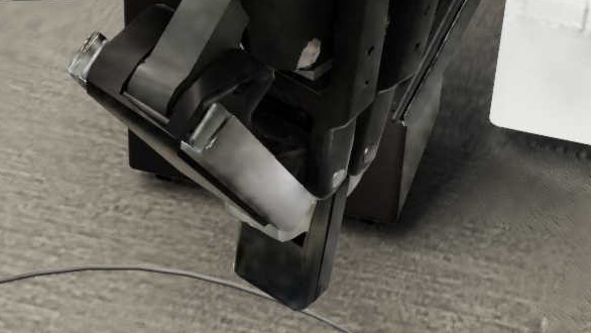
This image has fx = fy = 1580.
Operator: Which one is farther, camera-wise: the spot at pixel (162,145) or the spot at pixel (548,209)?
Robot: The spot at pixel (548,209)
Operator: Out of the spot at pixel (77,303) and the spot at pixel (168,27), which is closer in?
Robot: The spot at pixel (168,27)
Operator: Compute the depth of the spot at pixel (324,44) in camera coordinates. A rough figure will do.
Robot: 32 centimetres
